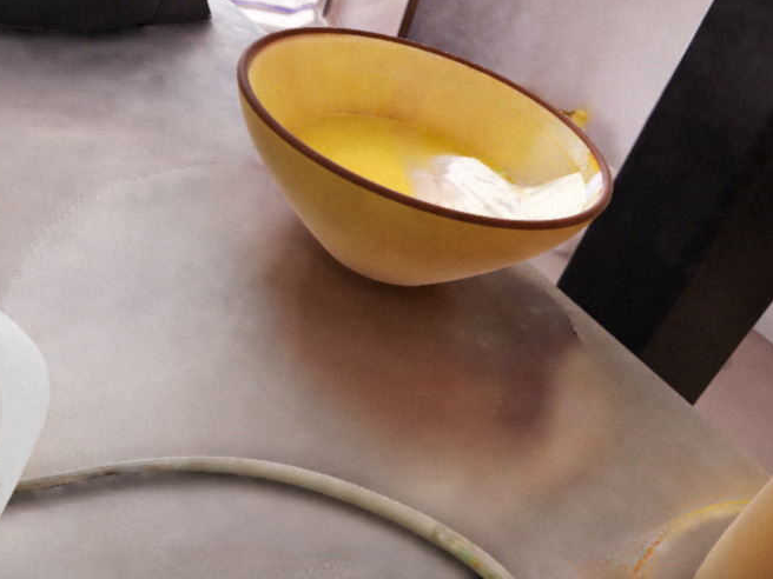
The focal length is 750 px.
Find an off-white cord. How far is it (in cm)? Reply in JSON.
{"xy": [473, 554], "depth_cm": 25.3}
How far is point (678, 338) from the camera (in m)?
0.70
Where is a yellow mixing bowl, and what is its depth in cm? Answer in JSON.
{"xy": [380, 121], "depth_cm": 43.3}
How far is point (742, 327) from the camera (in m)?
0.72
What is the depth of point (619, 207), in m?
0.72
